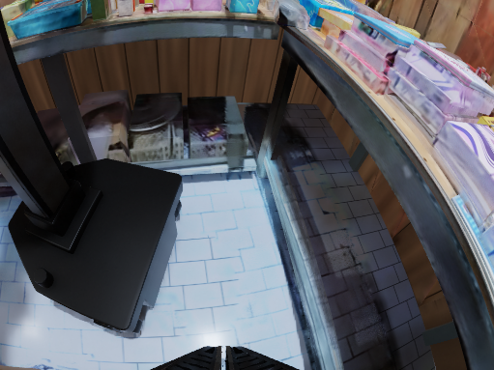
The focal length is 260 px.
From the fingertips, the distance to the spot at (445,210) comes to 38.2 cm.
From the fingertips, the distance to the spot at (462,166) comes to 42.8 cm.
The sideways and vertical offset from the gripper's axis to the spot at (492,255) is 37.0 cm right and 4.5 cm down.
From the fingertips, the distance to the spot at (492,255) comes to 39.5 cm.
